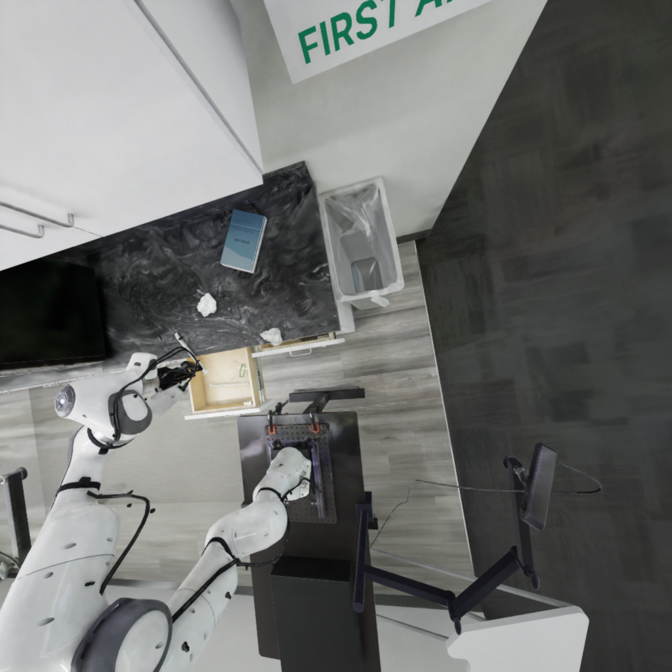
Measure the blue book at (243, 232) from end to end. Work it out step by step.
True size ≈ 23.0 cm
Edge pixels: (235, 267), (249, 212)
Size in the image = √((249 - 235)² + (267 - 212)²) = 57 px
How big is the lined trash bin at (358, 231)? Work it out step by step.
True size ≈ 48.6 cm
Edge pixels: (347, 193), (372, 301)
Size in the image = √((372 - 347)² + (301 - 193)²) = 111 px
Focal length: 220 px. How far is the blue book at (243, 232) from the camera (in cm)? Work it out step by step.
Distance from the camera = focal length × true size / size in the image = 220 × 23.0 / 57 = 88.8 cm
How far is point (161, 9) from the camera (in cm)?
22.7
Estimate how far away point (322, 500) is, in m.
0.968
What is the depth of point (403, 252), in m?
1.636
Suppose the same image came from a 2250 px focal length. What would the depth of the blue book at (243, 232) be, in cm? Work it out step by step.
Distance from the camera = focal length × true size / size in the image = 2250 × 23.0 / 57 = 907.9 cm
